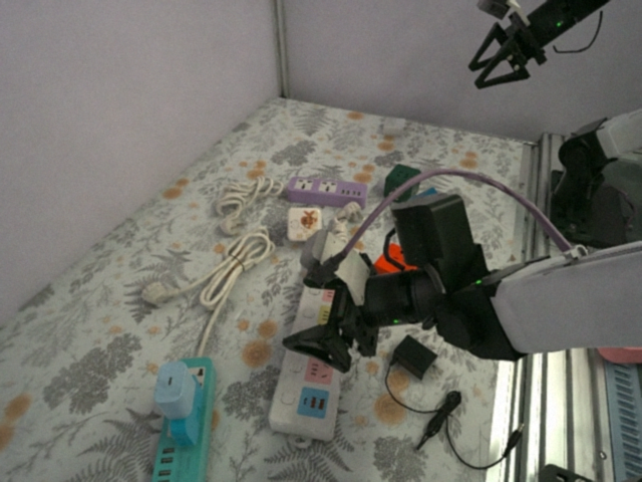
Input: Determine whether the purple power strip at <321, 190> is positioned at a distance of less than 30 centimetres from the camera. True or false?
Output: false
Input: I need to know which of the white power strip at <305, 385> and the light blue block at <169, 386> is farther from the camera.
Output: white power strip
Input: Measure how far the purple power strip at <321, 190> and the light blue block at <169, 386> are from each other. Use cm. No need to be exact. Leave out the unit.
Output: 48
